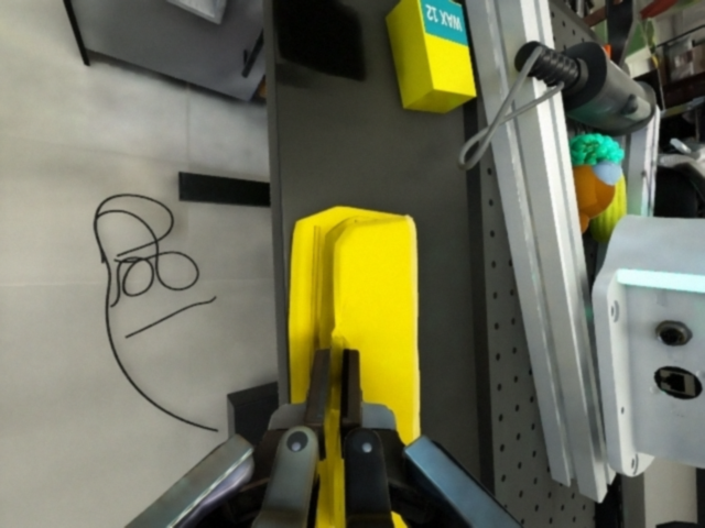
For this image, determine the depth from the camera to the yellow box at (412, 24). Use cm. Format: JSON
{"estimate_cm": 18.8}
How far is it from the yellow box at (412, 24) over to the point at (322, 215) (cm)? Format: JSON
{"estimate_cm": 13.5}
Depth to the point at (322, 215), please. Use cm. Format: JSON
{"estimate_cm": 16.9}
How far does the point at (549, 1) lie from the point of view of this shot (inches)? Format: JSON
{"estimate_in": 12.2}
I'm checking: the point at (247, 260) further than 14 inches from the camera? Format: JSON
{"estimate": true}
